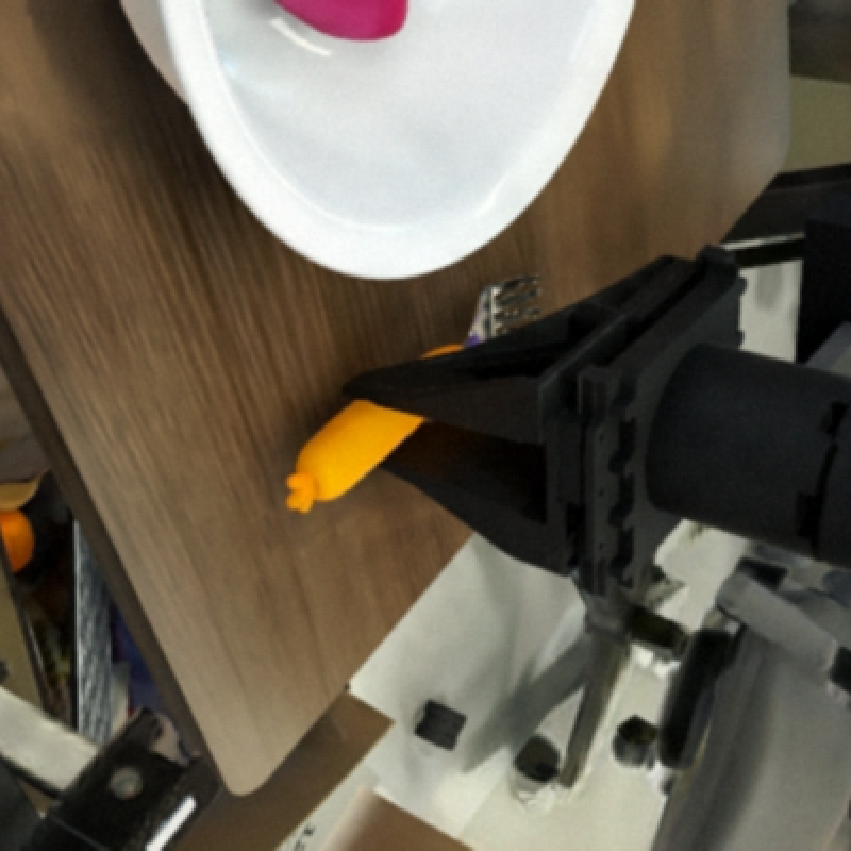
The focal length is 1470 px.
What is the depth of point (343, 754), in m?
1.399
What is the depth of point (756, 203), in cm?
74.9
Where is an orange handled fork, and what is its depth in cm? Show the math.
Location: (386, 430)
Edge pixels: (325, 427), (365, 473)
Apparent span = √((365 − 325)² + (473 − 427)²) = 61 px
Physical span ≈ 2.0 cm
Depth = focal length × physical span ÷ apparent span = 1470 × 2.0 ÷ 61 = 48.2 cm
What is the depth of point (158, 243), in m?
0.414
